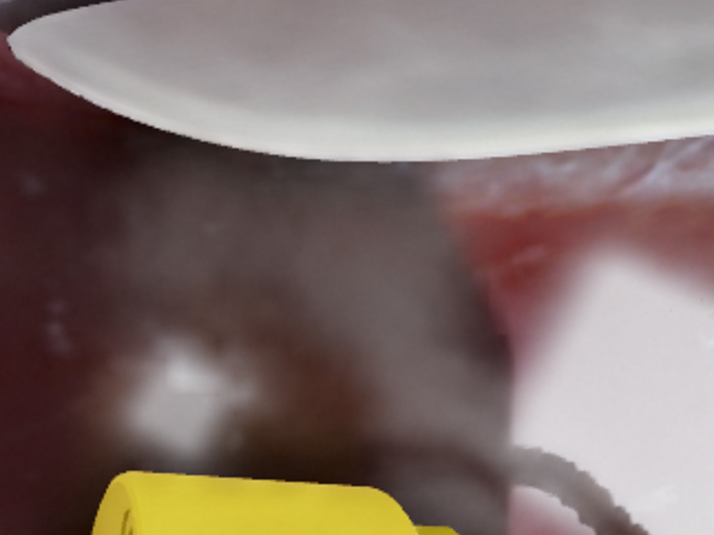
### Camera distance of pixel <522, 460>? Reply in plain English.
The distance between the lens and pixel <522, 460> is 11.4 cm.

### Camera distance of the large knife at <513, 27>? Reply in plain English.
The distance between the lens and the large knife at <513, 27> is 8.9 cm.

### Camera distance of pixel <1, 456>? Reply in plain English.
The distance between the lens and pixel <1, 456> is 9.1 cm.

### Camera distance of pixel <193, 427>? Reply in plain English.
The distance between the lens and pixel <193, 427> is 9.8 cm.

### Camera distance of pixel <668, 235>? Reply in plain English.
The distance between the lens and pixel <668, 235> is 11.6 cm.

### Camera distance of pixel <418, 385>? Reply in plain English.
The distance between the lens and pixel <418, 385> is 10.7 cm.

